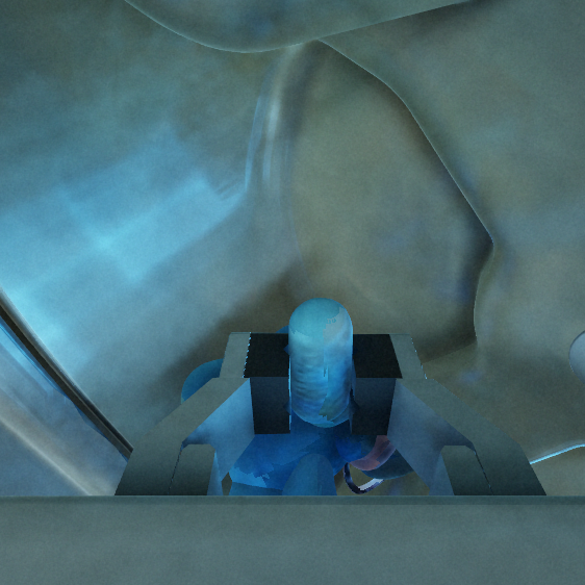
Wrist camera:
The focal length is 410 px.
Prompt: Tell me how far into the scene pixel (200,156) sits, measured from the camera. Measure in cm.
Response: 10.4 centimetres

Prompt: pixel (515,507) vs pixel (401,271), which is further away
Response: pixel (401,271)

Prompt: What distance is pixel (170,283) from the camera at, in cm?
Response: 12.0 centimetres

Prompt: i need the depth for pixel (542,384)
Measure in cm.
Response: 11.2 centimetres

